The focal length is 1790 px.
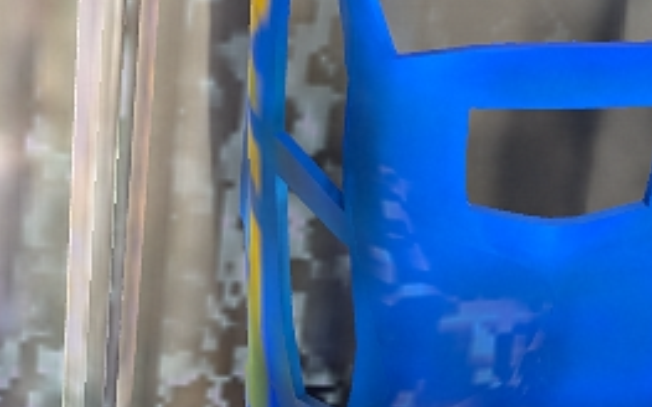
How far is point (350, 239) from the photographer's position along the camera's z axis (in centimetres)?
15.8

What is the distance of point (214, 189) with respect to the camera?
0.197 meters

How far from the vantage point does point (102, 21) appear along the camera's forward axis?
182 millimetres

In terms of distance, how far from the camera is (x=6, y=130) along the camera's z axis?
19.1 centimetres

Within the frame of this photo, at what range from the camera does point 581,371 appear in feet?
0.539

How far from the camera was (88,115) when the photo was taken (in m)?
0.189

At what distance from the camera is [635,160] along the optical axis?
0.653 ft

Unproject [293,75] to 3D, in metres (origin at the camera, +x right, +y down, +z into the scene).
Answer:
(-0.003, -0.013, 0.190)

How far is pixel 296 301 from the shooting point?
20.5 centimetres

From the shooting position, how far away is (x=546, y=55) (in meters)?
0.149
